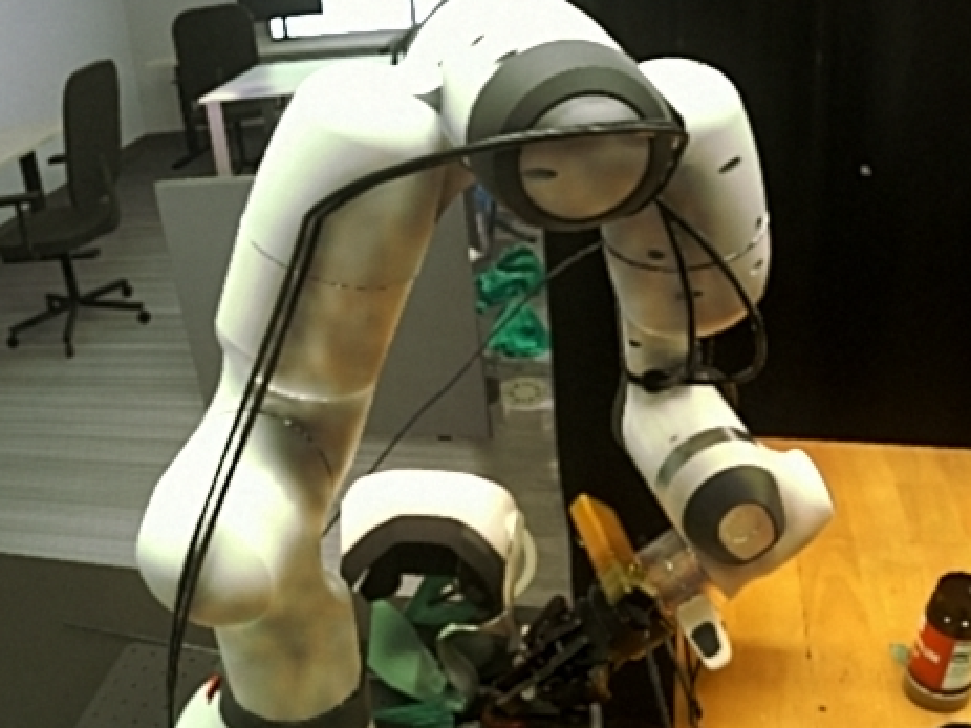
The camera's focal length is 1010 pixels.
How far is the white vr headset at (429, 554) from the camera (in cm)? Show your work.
Actual size ≈ 22.7 cm
Endpoints: (417, 698), (437, 472)
Size in pixels = √((437 − 417)² + (698 − 472)²) = 227 px
Depth = focal length × actual size ÷ size in pixels = 1010 × 22.7 ÷ 227 = 101.0 cm
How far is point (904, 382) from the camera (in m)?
1.34
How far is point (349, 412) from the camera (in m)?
0.68
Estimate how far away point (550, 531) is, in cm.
265.7
